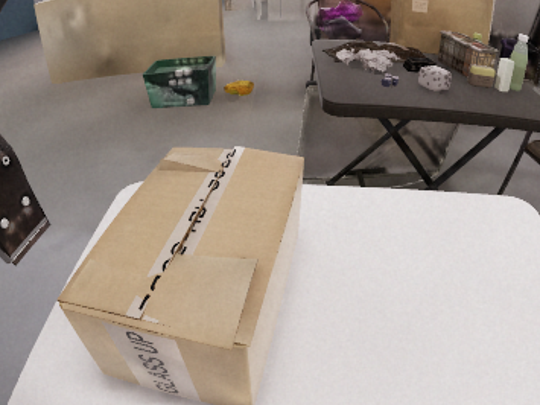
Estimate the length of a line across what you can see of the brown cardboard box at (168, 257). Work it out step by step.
Physical size ≈ 15.7 cm
Edges: (97, 240), (284, 287)
Size in the image = √((284 − 97)² + (287 − 240)²) = 193 px
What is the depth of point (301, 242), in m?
0.44
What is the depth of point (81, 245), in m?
1.65
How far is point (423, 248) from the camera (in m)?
0.43
